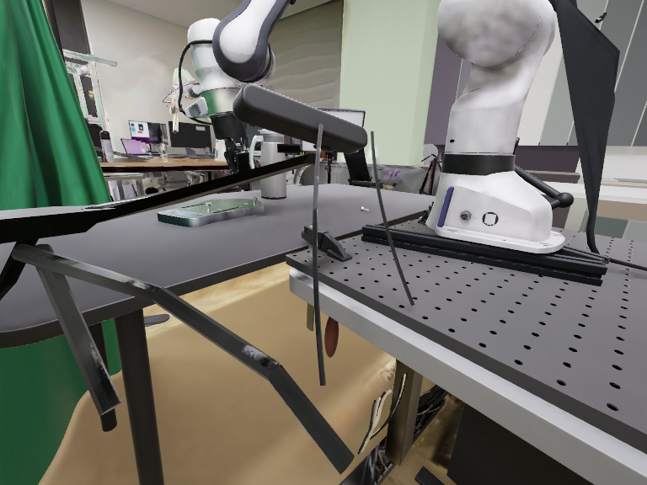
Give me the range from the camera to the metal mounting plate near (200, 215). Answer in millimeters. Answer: 644 millimetres.
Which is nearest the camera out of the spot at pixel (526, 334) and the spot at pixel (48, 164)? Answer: The spot at pixel (526, 334).
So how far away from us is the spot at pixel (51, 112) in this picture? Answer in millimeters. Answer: 855 millimetres.
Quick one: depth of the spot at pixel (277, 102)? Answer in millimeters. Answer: 297 millimetres.
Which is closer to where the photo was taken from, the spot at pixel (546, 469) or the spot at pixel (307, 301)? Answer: The spot at pixel (307, 301).
